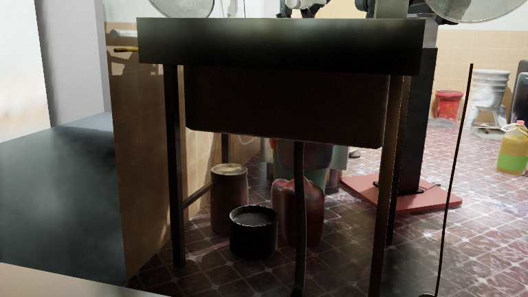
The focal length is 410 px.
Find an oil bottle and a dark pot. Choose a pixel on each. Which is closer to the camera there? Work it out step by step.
Oil bottle: at (514, 142), depth ≈ 248.4 cm
Dark pot: at (249, 225), depth ≈ 156.3 cm
Compare the depths: 156.3 < 248.4
Closer: dark pot
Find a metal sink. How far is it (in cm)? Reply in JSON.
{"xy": [249, 95], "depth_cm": 128.1}
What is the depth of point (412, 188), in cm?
212.4
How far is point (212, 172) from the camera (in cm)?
167.5
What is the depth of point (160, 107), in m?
1.514
